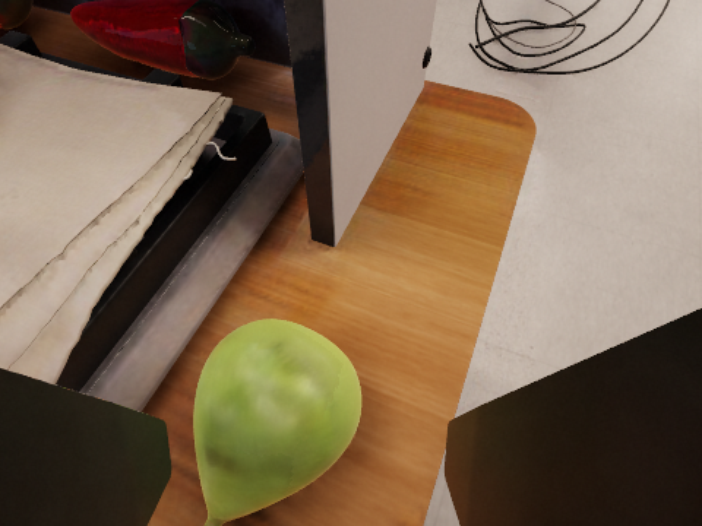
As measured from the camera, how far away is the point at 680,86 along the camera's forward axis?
1074mm

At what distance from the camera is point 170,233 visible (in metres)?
0.118

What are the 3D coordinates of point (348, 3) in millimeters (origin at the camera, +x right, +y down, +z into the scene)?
(-1, -54, 92)

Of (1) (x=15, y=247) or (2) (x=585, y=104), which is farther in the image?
(2) (x=585, y=104)

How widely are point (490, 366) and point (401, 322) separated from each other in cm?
59.9

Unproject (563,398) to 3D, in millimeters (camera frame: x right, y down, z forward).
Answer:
(20, 12, 41)

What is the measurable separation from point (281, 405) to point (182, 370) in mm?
52

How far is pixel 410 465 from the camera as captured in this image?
0.352ft

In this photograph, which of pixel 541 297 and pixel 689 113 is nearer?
pixel 541 297

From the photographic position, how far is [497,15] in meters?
1.268

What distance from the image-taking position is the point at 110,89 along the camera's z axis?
13.0 cm

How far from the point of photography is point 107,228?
3.95 inches

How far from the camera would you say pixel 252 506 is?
0.288ft

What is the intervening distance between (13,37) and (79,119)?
71 millimetres

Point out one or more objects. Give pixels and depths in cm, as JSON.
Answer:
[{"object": "green balloon shaped toy", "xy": [265, 411], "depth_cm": 8.0}]

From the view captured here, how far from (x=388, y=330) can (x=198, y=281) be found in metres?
0.056

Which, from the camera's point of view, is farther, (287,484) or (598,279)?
(598,279)

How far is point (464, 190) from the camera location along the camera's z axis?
0.159 m
